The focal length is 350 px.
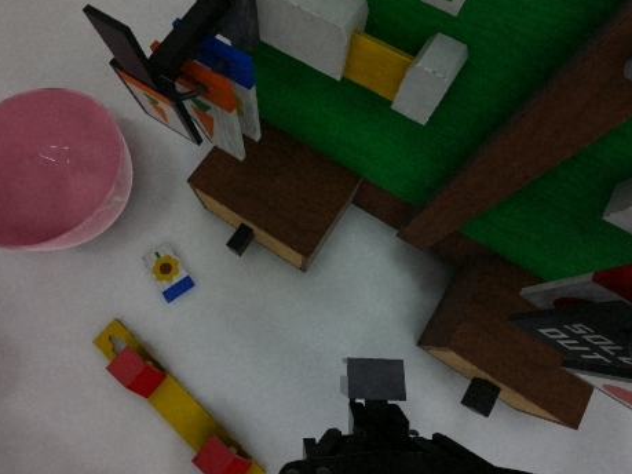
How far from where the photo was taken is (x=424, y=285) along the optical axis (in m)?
0.339

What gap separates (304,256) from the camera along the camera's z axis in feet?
0.888

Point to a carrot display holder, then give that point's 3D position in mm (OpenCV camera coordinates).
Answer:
(128, 62), at (-77, -71, 134)

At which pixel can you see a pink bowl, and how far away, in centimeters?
(66, 163), 33.4 centimeters

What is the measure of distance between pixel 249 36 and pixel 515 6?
0.117 metres

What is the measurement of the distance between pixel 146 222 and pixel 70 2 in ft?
1.049

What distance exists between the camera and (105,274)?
0.317 metres

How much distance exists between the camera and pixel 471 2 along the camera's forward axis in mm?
139

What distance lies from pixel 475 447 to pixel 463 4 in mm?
320

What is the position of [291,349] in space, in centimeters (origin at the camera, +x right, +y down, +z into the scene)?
(-2.4, 10.2, 31.3)

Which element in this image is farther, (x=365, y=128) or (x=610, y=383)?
(x=365, y=128)

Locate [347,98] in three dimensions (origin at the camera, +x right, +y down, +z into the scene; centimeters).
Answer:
(1.9, -8.7, 22.1)

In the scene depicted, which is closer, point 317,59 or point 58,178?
point 317,59

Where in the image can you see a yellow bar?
(152, 379)

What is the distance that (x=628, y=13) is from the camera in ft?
0.355

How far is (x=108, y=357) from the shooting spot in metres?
0.293

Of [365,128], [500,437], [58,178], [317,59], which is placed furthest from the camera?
[58,178]

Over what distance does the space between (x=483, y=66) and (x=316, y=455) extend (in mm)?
175

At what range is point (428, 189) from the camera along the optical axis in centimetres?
25.9

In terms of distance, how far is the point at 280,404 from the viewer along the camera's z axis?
0.982ft

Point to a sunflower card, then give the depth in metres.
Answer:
[168, 265], 0.321 metres
